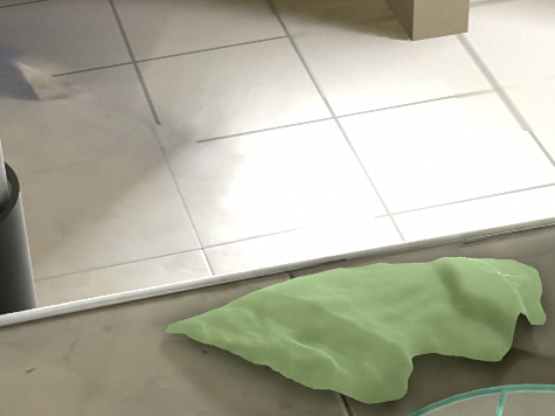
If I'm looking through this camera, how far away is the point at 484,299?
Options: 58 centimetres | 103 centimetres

103 centimetres

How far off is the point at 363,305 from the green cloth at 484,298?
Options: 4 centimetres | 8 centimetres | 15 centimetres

8 centimetres

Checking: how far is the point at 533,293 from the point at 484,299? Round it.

4 centimetres.

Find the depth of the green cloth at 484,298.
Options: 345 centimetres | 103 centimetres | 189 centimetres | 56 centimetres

103 centimetres

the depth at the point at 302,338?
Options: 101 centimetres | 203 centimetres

101 centimetres

